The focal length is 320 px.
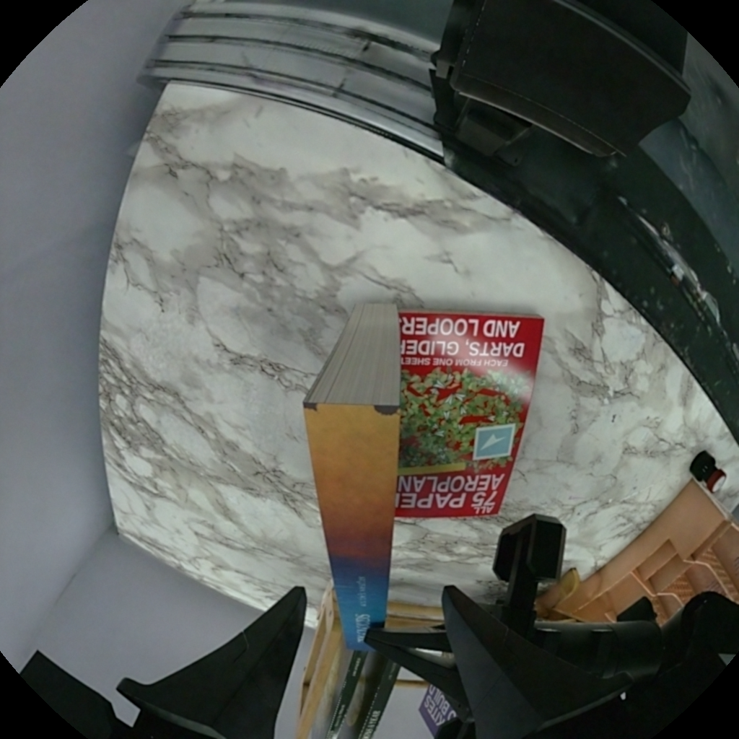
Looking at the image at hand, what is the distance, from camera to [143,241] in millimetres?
222

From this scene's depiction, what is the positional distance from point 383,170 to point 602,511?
0.437m

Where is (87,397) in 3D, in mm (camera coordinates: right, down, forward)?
(-393, 39, 324)

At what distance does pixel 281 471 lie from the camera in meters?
0.304

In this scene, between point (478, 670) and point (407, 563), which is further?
point (407, 563)

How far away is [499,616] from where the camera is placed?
0.123m

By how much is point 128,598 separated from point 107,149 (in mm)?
688

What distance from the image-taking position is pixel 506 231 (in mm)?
201

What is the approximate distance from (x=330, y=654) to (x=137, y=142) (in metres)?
0.558

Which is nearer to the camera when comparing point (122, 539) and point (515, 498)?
point (515, 498)

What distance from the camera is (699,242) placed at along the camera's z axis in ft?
0.555

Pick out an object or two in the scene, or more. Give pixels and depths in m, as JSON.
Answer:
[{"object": "wooden shelf", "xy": [331, 608], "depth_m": 0.279}, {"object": "small dark cylinder", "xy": [705, 468], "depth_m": 0.237}, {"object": "book", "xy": [361, 405], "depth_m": 0.086}]

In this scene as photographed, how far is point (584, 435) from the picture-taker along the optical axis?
259 mm

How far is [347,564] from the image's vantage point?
0.117m

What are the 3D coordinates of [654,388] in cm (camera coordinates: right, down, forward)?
(28.9, 1.9, 23.3)

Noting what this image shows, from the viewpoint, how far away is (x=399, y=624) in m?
0.271

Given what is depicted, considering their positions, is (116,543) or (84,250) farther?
(116,543)

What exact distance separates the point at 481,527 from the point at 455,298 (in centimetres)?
25.6
